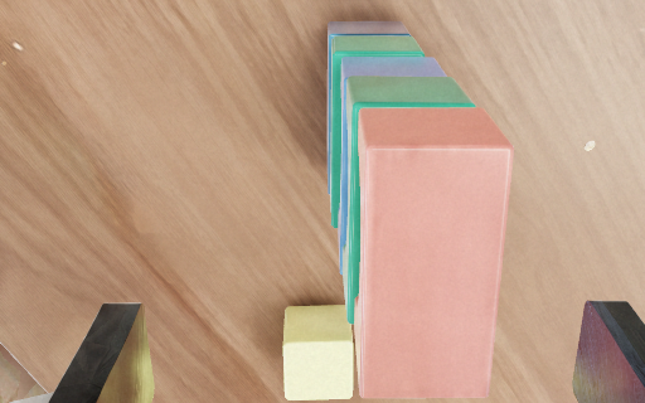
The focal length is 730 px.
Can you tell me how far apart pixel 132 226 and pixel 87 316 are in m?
0.05

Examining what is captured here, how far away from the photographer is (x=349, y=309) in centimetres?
19.0

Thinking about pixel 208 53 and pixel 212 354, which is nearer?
pixel 208 53

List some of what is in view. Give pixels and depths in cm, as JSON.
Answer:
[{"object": "yellow cube", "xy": [325, 368], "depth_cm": 30.0}]

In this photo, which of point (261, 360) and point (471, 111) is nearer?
point (471, 111)

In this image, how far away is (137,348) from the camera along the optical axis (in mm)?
131

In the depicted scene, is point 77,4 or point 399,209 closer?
point 399,209

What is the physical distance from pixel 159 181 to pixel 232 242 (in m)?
0.04

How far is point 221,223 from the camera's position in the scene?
1.013ft

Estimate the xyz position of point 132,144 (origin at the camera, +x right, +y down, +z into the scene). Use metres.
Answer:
(-0.076, -0.023, 0.295)

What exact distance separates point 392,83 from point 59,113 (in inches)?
6.29

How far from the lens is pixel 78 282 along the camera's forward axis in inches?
12.56

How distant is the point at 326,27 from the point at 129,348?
18.1 cm

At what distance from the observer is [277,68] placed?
28.4 centimetres

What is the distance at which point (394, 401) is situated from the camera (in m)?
0.34

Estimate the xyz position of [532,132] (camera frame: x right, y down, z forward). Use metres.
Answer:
(0.084, -0.028, 0.294)

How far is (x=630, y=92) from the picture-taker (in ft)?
0.94

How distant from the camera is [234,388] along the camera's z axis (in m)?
0.34
